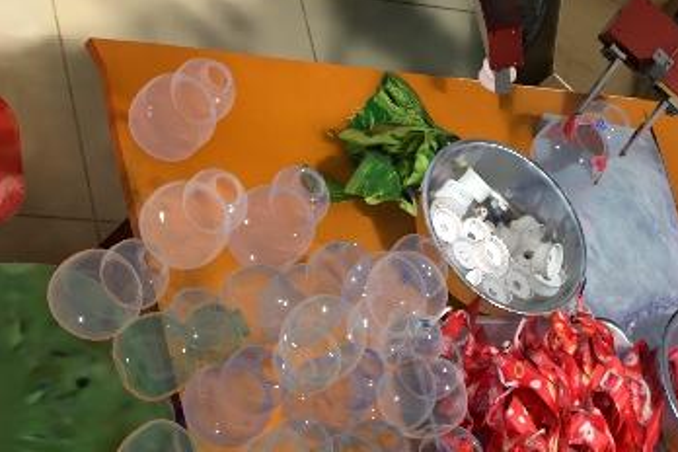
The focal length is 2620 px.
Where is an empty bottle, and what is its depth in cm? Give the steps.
Pixel: (176, 221)
Edge pixels: (165, 184), (225, 244)
Apparent span = √((225 − 165)² + (244 − 184)²) = 85 px
Physical span ≈ 9.8 cm
Distance = focal length × physical span / apparent span = 2620 × 9.8 / 85 = 302.1 cm
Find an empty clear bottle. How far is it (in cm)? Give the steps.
Pixel: (76, 291)
Edge pixels: (59, 323), (155, 245)
Apparent span = √((155 − 59)² + (323 − 245)²) = 124 px
Physical span ≈ 14.2 cm
Distance = focal length × physical span / apparent span = 2620 × 14.2 / 124 = 300.0 cm
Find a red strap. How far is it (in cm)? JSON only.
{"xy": [489, 392], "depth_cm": 316.0}
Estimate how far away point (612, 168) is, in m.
3.58
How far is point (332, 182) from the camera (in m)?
3.26
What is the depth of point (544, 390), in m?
3.19
